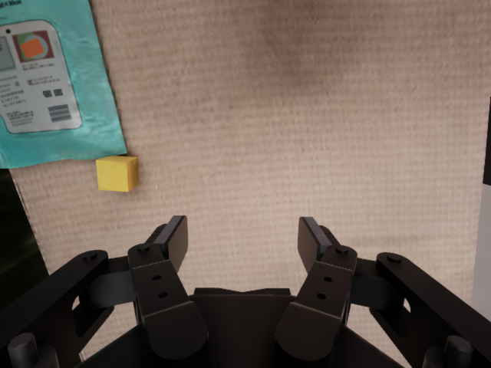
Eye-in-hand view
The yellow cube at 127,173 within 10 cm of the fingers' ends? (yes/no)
No

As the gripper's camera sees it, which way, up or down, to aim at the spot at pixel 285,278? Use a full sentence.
To be aimed dead at the spot at pixel 285,278, I should move in my camera view down.

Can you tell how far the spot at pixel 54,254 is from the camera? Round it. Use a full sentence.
The spot at pixel 54,254 has a depth from the camera of 36 cm.

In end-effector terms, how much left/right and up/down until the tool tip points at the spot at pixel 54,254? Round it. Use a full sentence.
To line the gripper up with the spot at pixel 54,254, it should move 26 cm left and 12 cm down.

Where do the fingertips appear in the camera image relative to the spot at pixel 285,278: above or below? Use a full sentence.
In the camera image, the fingertips are above the spot at pixel 285,278.

